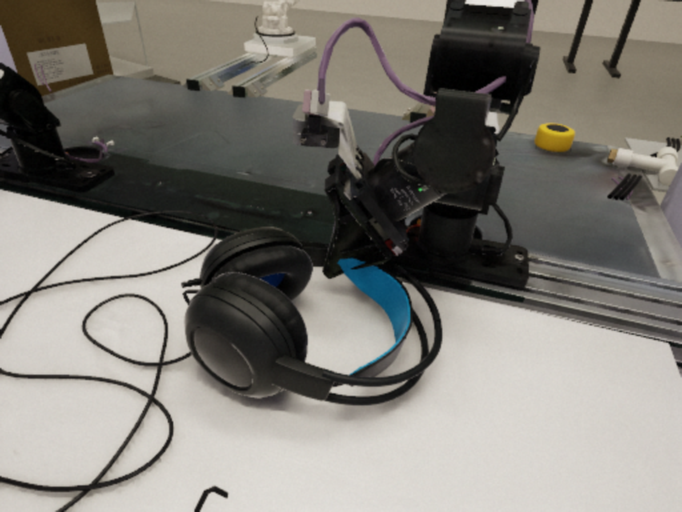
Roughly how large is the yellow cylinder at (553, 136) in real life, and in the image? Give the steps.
Real size ≈ 6.5 cm
Endpoints: (537, 132), (572, 142)
Apparent size = √((572 − 537)² + (142 − 132)²) = 36 px
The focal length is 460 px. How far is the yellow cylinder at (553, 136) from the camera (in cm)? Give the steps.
Distance from the camera = focal length × real size ÷ apparent size = 460 × 6.5 ÷ 36 = 83.1 cm
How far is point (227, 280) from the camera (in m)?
0.365
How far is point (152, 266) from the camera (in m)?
0.531
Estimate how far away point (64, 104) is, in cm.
96.0
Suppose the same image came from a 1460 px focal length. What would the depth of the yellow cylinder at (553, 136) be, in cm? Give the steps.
Distance from the camera = focal length × real size ÷ apparent size = 1460 × 6.5 ÷ 36 = 263.6 cm
